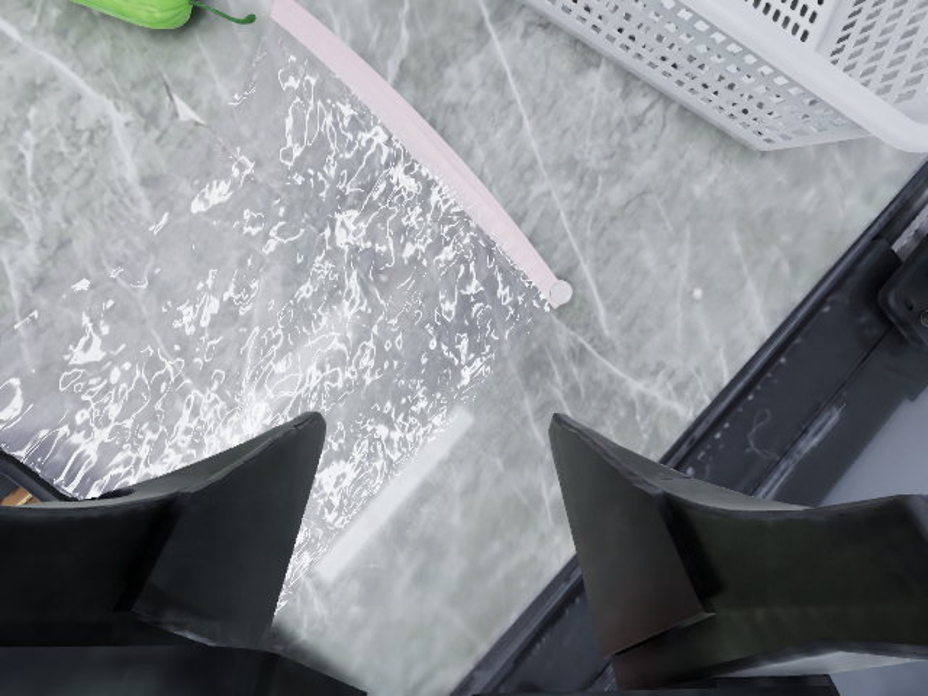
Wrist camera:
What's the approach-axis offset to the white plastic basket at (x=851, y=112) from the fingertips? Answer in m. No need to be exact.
0.15

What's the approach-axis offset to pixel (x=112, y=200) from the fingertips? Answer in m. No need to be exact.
0.16

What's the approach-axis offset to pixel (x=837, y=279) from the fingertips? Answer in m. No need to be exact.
0.19

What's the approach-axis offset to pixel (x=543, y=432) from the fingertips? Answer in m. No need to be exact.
0.08

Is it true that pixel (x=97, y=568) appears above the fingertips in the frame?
no

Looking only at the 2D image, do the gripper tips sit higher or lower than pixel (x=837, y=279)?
lower

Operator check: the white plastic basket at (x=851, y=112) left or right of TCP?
right

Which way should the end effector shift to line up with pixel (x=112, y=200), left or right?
left

